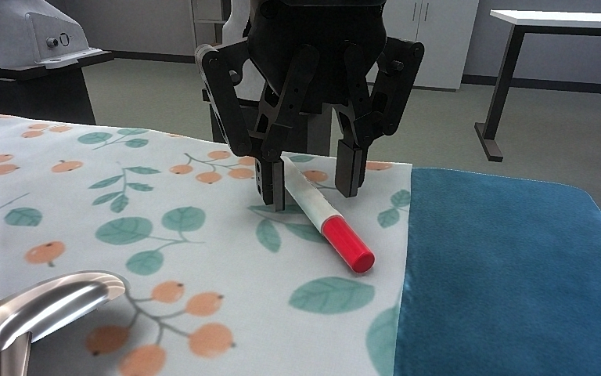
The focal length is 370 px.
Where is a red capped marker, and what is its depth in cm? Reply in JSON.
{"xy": [307, 204], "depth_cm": 24.5}
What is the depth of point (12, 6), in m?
0.587
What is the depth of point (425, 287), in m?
0.200
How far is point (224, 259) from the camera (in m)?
0.216
